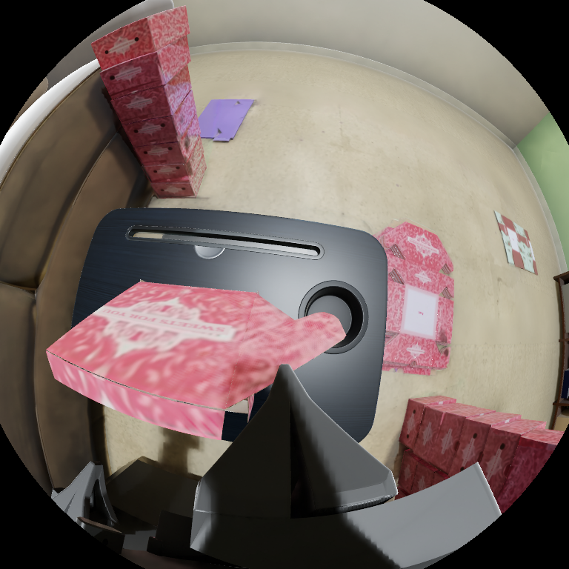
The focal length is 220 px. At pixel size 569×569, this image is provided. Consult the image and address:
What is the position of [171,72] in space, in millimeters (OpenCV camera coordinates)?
(-219, -411, 238)

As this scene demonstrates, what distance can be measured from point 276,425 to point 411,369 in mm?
632

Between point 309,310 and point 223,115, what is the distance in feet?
3.03

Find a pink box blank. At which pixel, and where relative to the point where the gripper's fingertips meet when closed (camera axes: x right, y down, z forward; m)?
(418, 275), offset (0.406, -0.073, 0.468)

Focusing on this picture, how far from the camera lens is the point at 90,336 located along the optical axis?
0.11 meters

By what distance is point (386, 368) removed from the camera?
0.52 m

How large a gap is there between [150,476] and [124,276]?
1.646 feet

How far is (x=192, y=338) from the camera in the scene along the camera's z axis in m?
0.13

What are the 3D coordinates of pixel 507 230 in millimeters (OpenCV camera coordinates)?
(1202, -290, 711)

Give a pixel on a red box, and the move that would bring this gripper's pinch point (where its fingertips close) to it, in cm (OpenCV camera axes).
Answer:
(172, 64), offset (-21.7, -47.4, 12.0)

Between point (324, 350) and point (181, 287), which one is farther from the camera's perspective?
point (181, 287)

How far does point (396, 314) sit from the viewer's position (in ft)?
1.77

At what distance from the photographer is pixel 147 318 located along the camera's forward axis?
0.484ft

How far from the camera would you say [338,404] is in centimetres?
27.2

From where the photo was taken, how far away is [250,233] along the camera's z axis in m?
0.32

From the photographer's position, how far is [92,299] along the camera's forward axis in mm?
283

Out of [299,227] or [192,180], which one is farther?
[192,180]

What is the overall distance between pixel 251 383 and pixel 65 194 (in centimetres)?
49.3

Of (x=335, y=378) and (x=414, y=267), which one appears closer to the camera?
(x=335, y=378)
